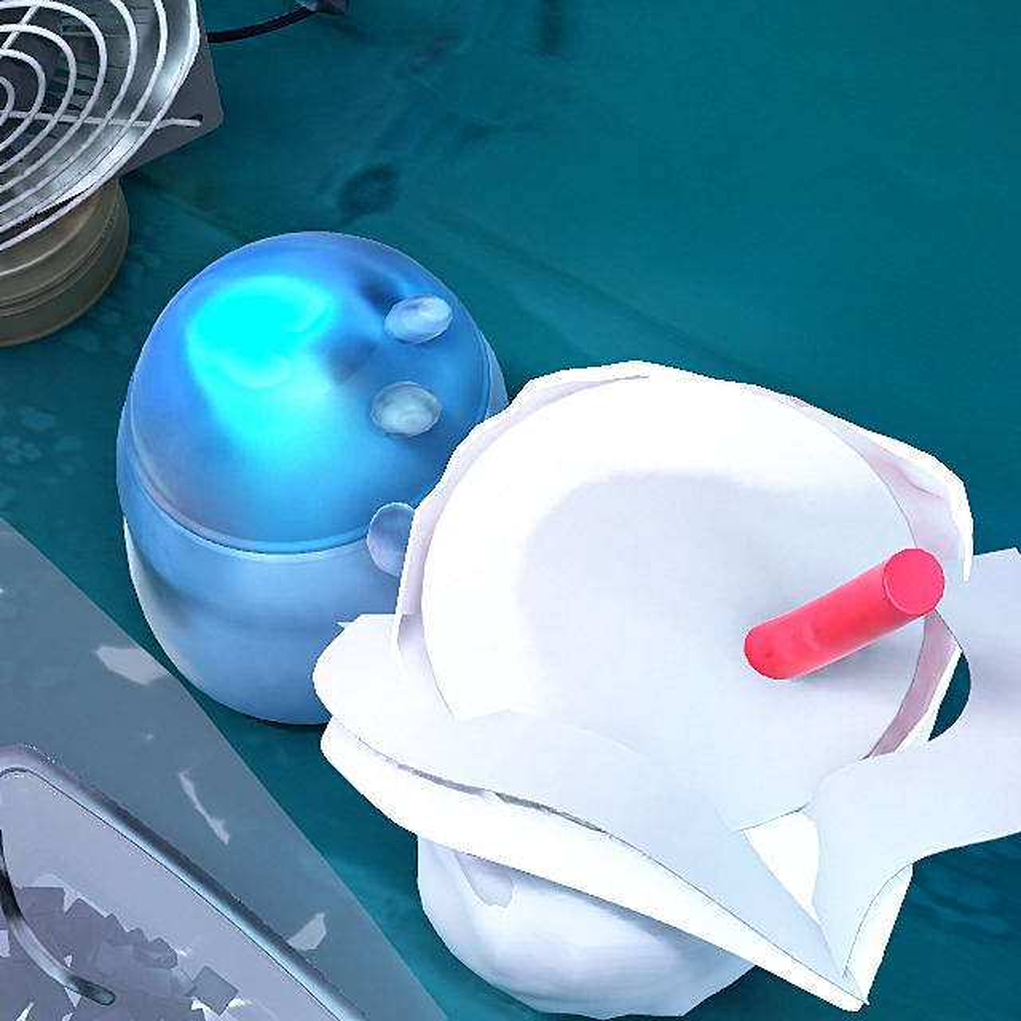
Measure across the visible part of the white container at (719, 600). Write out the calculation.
True span ~ 9.6 cm
Edge pixels: (451, 494), (914, 678)
Apparent span = sqrt((914 - 451)**2 + (678 - 494)**2) = 498 px
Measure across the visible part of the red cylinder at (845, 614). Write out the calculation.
True span ~ 1.1 cm
Edge pixels: (832, 590), (862, 647)
Apparent span = sqrt((862 - 832)**2 + (647 - 590)**2) = 64 px
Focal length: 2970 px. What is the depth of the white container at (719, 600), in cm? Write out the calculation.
Depth = focal length * true span / apparent span = 2970 * 9.6 / 498 = 57.3 cm
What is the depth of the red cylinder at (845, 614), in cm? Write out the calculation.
Depth = focal length * true span / apparent span = 2970 * 1.1 / 64 = 51.0 cm
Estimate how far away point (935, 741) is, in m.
0.552
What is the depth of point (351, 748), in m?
0.560
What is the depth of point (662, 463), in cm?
57.7
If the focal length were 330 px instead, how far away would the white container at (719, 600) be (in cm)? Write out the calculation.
Depth = focal length * true span / apparent span = 330 * 9.6 / 498 = 6.4 cm
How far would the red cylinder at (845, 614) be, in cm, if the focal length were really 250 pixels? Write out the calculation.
Depth = focal length * true span / apparent span = 250 * 1.1 / 64 = 4.3 cm
